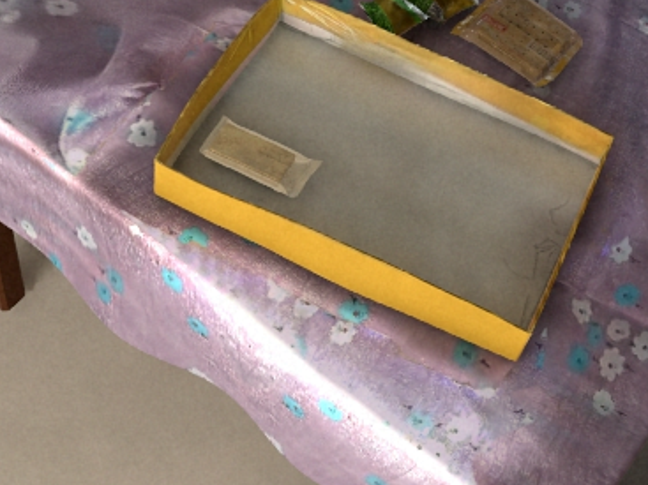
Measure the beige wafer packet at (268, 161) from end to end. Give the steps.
Real span: about 8.9 cm
Opposite edges: (209, 134), (307, 179)
Span in the image = sqrt((307 - 209)^2 + (179 - 134)^2) = 108 px
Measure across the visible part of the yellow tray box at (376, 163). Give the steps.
Real span: about 33.1 cm
Opposite edges: (200, 84), (568, 250)
Span in the image = sqrt((568 - 200)^2 + (250 - 84)^2) = 404 px
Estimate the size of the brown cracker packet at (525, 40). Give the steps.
Real span: about 10.0 cm
Opposite edges: (478, 6), (562, 67)
Span in the image = sqrt((562 - 478)^2 + (67 - 6)^2) = 104 px
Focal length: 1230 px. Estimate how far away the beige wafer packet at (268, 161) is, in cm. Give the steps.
Depth = focal length * real span / span in the image = 1230 * 8.9 / 108 = 101.4 cm
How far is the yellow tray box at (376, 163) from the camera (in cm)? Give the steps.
Depth = focal length * real span / span in the image = 1230 * 33.1 / 404 = 100.8 cm
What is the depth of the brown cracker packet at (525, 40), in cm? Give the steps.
Depth = focal length * real span / span in the image = 1230 * 10.0 / 104 = 118.3 cm
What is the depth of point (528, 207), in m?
1.02
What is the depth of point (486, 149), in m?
1.05
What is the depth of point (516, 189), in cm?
103.1
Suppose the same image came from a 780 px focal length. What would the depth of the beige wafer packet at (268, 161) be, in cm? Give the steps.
Depth = focal length * real span / span in the image = 780 * 8.9 / 108 = 64.3 cm
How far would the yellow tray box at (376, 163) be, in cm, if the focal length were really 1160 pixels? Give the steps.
Depth = focal length * real span / span in the image = 1160 * 33.1 / 404 = 95.0 cm
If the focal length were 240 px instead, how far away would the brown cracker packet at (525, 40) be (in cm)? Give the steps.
Depth = focal length * real span / span in the image = 240 * 10.0 / 104 = 23.1 cm
